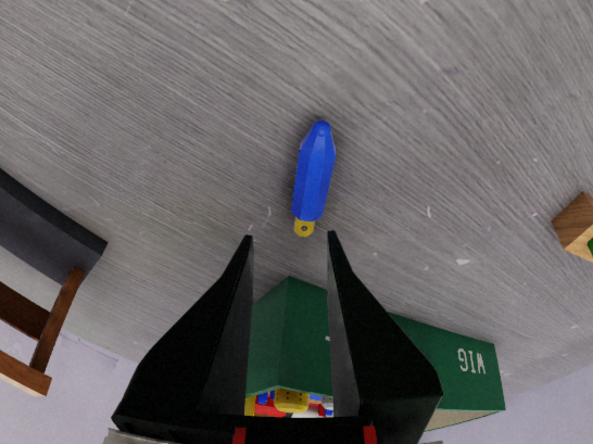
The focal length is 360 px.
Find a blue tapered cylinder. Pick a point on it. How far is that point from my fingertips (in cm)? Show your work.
Where the fingertips would meet: at (292, 261), depth ≈ 14.5 cm
Blue tapered cylinder: at (310, 176), depth ≈ 16.7 cm
Ahead = object depth − fingertip depth = 16.7 − 14.5 = 2.2 cm
Right of the fingertips ≈ 0.8 cm
Down from the fingertips ≈ -3.6 cm
Distance = √(ahead² + right² + down²) = √(2.2² + 0.8² + (-3.6)²) = 4.3 cm
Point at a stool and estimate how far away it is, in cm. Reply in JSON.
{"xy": [80, 248], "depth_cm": 23.5}
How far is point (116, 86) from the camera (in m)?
0.157
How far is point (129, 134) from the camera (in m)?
0.177
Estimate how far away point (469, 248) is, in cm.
22.6
